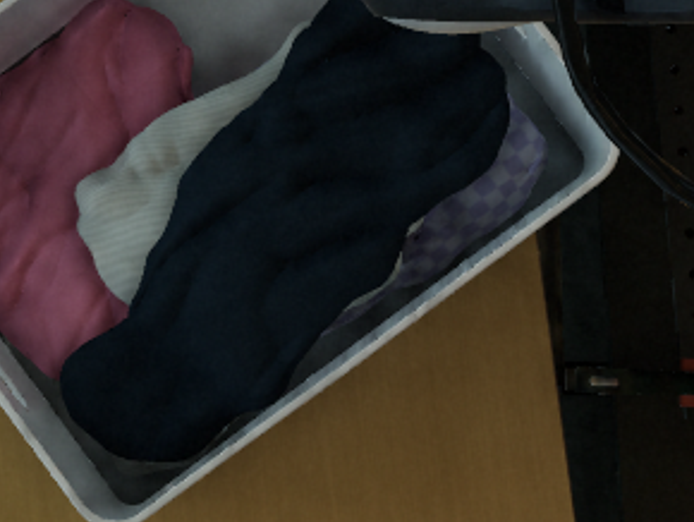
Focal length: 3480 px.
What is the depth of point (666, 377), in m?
2.088
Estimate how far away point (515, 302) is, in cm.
215.4
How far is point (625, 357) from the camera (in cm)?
213.1
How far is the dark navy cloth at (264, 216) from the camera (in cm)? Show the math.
True span ≈ 12.8 cm
Edge pixels: (196, 156), (358, 298)
Apparent span = √((358 - 196)² + (298 - 156)²) = 215 px
Distance = focal length × true span / apparent span = 3480 × 12.8 / 215 = 207.2 cm
